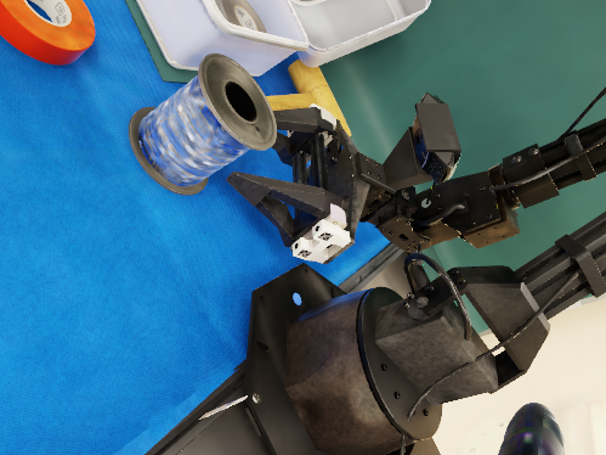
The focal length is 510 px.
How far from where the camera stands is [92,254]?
1.097 feet

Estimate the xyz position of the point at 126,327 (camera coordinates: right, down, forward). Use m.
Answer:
(-0.113, 0.065, 0.330)

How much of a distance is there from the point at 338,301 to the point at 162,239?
0.482ft

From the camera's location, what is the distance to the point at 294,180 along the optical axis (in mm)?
483

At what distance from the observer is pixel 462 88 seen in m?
0.717

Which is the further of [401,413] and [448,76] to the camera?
[448,76]

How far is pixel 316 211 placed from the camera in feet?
1.350

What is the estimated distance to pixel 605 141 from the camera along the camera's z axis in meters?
0.419

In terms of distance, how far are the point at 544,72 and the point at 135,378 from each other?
626 millimetres

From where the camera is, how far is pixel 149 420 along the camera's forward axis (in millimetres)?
295

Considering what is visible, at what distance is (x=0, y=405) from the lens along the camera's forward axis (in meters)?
0.254

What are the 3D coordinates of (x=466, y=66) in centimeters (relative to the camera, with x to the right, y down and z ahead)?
(23.0, -22.5, 70.9)

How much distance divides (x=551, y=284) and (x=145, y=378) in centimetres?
28.2

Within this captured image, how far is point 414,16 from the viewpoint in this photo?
2.075 ft

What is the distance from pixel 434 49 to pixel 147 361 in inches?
23.47

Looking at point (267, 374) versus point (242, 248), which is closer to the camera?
point (267, 374)

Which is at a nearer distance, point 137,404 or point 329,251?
point 137,404
